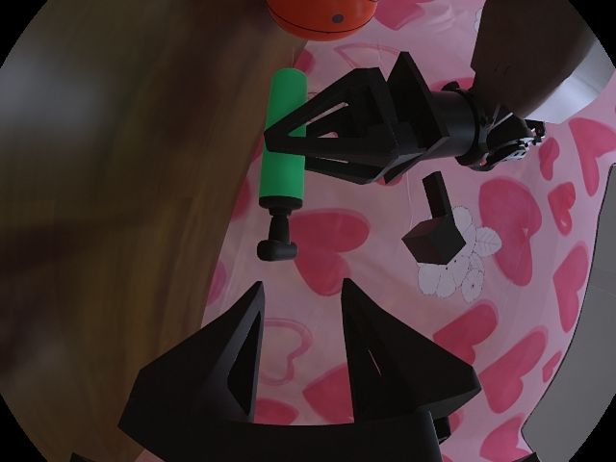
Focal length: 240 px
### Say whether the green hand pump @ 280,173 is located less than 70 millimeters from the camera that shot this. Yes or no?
No.

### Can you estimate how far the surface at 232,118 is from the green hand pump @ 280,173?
181 millimeters.

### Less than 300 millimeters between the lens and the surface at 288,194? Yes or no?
Yes.

